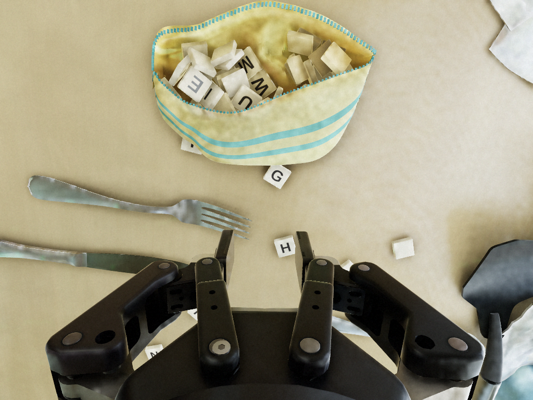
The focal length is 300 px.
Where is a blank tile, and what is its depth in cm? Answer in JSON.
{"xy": [403, 250], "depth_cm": 30.1}
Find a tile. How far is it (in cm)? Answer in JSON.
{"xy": [201, 84], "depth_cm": 22.6}
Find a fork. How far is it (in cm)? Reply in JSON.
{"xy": [184, 213], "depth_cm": 28.9}
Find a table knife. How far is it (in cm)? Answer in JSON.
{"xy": [132, 261], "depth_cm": 30.8}
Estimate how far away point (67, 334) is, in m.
0.096
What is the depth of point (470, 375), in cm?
9.2
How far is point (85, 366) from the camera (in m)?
0.091
